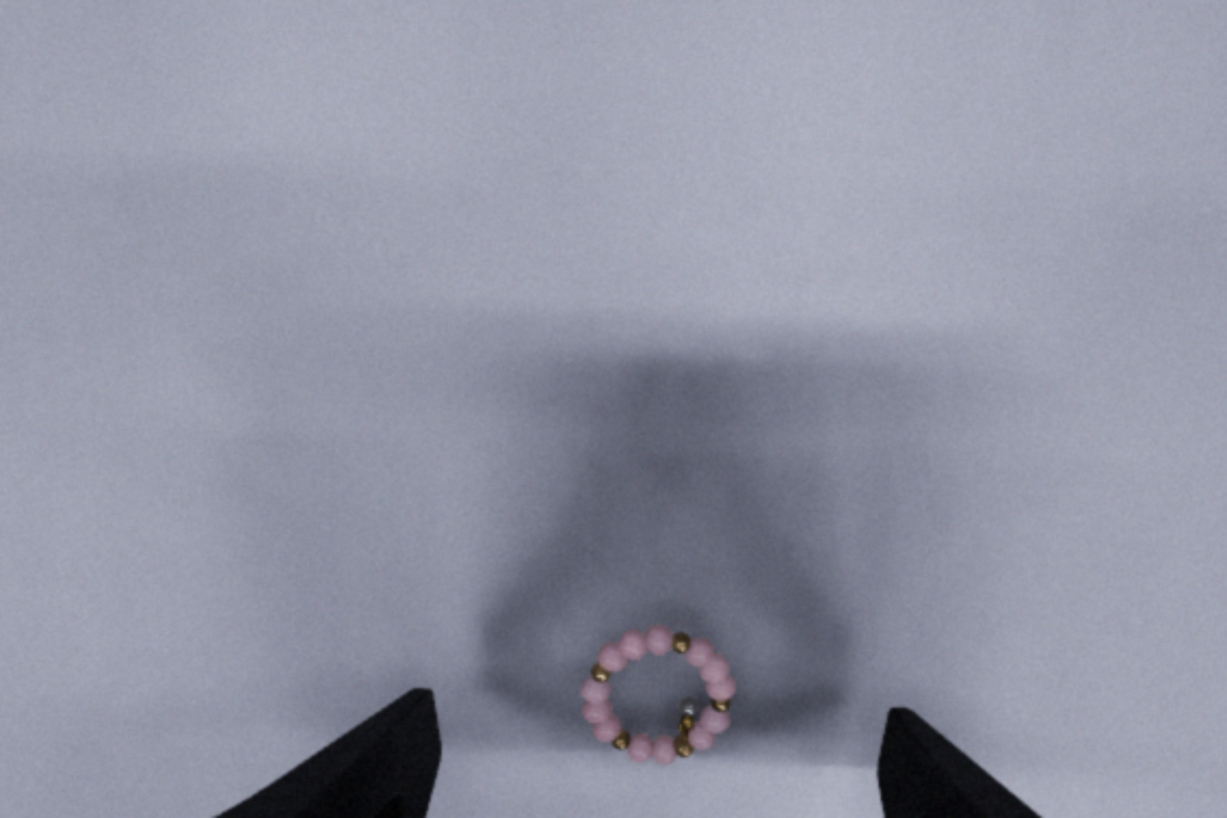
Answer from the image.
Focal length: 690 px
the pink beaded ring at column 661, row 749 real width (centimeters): 2.4
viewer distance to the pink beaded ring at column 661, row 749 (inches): 4.6
